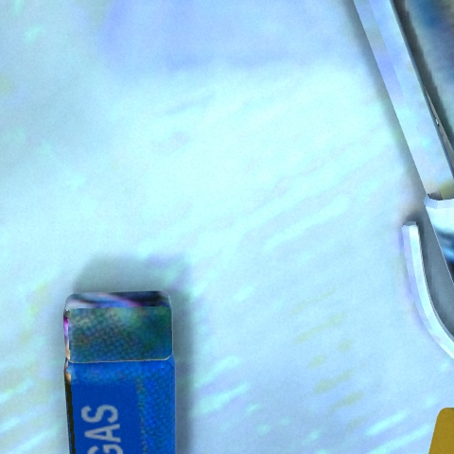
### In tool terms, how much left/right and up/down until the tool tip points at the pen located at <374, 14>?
Slide 4.1 centimetres to the right and 5.1 centimetres up.

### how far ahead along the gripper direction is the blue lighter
2.9 centimetres along the approach axis.

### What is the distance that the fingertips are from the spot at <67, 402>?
About 3.5 centimetres straight-line.

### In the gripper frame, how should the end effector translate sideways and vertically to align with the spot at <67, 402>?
Aligning the claw with the spot at <67, 402> in the gripper's own frame takes 1.2 centimetres to the left and 1.8 centimetres down.

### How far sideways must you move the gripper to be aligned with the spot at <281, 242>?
Roughly 3.0 centimetres to the right.

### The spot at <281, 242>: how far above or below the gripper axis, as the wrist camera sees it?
0.8 centimetres up in the tool frame.

